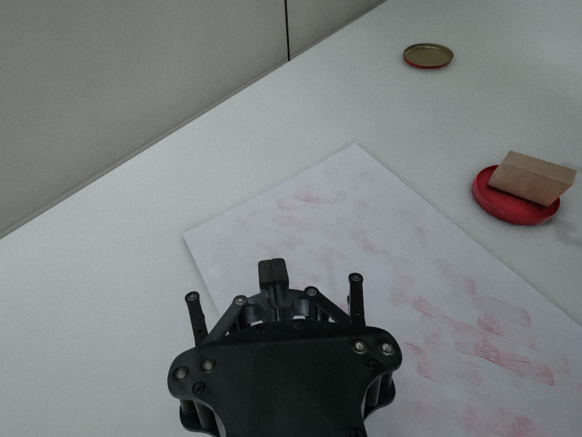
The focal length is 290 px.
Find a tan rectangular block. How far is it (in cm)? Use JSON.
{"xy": [513, 181], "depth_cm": 24.9}
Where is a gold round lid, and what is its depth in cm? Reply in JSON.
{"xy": [426, 58], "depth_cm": 42.7}
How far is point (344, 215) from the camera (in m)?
0.275
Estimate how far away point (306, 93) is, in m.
0.409
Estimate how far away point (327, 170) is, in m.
0.313
